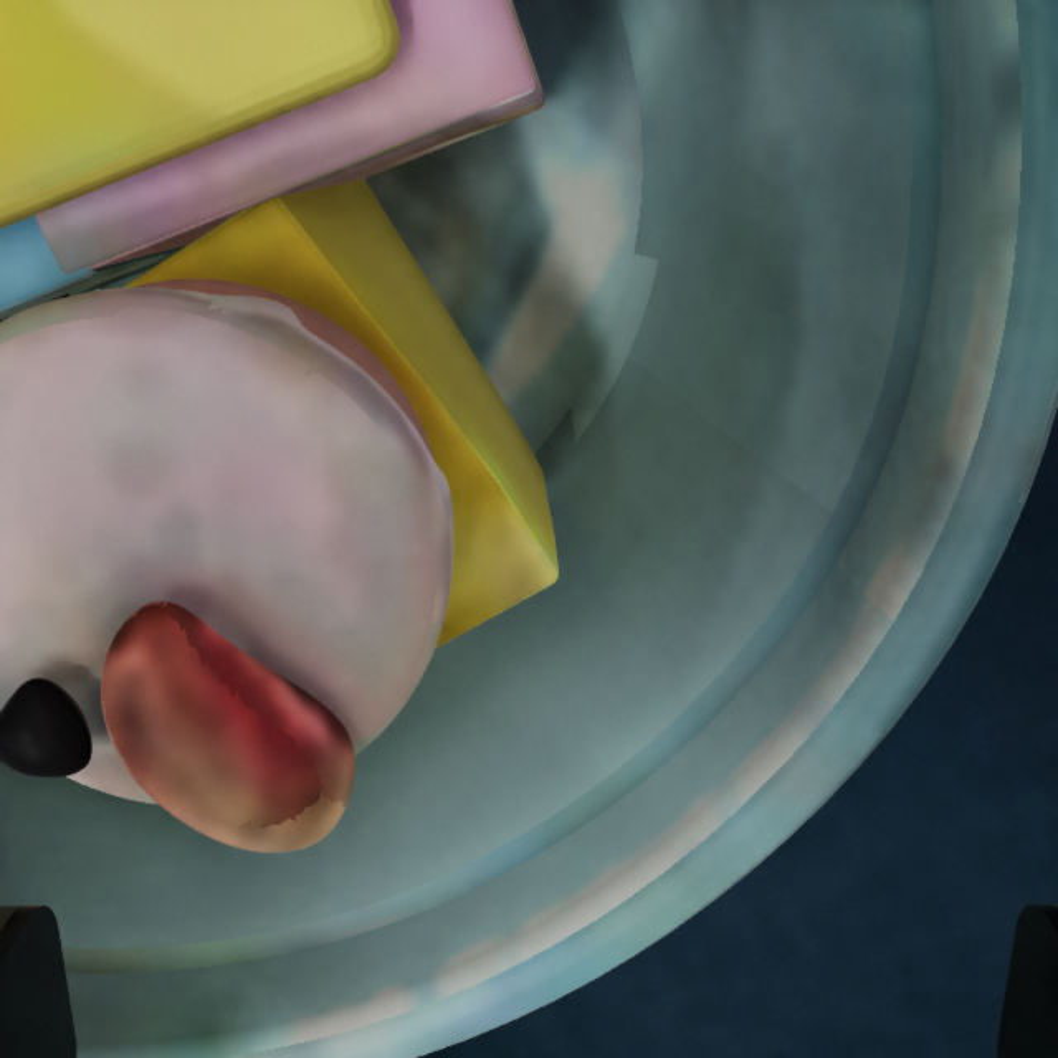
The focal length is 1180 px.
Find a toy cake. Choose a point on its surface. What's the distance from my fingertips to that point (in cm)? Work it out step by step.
Where the fingertips would meet: at (536, 944), depth ≈ 11.2 cm
Toy cake: at (204, 678), depth ≈ 13.2 cm
Forward = object depth - fingertip depth = 13.2 - 11.2 = 2.0 cm
Right of the fingertips ≈ -3.7 cm
Down from the fingertips ≈ -2.3 cm
Straight-line distance = √(forward² + right² + down²) = √(2.0² + (-3.7)² + (-2.3)²) = 4.8 cm
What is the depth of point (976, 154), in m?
0.135
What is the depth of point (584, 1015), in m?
0.280
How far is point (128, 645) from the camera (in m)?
0.131
